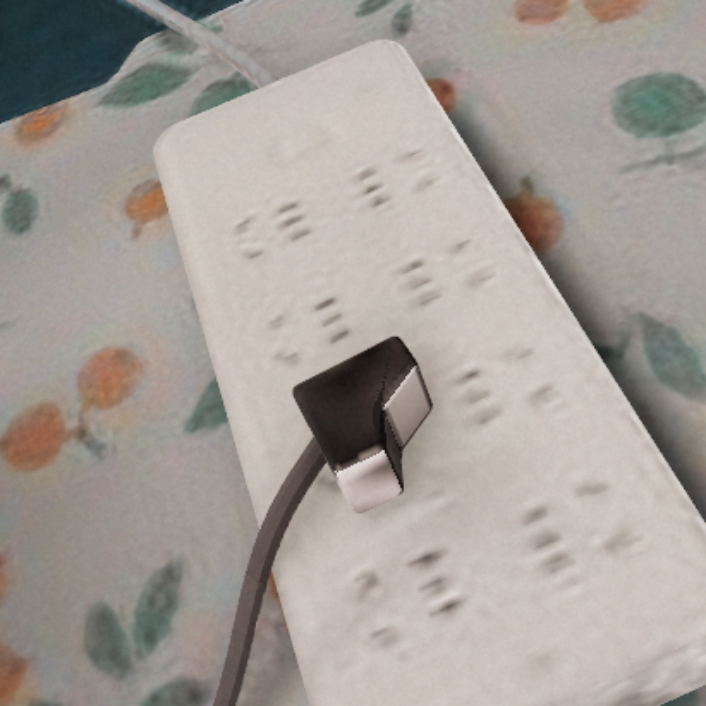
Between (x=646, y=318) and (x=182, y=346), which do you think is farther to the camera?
(x=182, y=346)

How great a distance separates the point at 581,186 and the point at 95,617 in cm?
18.5

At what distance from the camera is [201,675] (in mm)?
277

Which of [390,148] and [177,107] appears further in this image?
[177,107]

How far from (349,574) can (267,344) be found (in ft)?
0.238

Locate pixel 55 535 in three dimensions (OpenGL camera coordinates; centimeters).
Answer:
(-8.2, -5.0, -31.5)

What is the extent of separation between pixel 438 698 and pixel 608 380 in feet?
0.270

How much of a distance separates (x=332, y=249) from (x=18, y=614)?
128 mm

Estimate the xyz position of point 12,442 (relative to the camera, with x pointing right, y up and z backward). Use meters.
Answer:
(-0.102, -0.027, -0.340)

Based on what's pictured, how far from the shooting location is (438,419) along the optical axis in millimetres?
269

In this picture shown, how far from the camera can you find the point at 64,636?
294 millimetres

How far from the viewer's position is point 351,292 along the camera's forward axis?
301mm

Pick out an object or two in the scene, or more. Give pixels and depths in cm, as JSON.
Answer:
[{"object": "white power strip", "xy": [526, 547], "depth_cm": 24.4}]

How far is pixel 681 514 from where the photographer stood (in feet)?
0.783

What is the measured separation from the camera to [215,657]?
28.0 cm

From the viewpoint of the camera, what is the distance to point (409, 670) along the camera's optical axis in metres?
0.234

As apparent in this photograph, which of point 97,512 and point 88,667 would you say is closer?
point 88,667

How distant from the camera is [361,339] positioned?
291mm
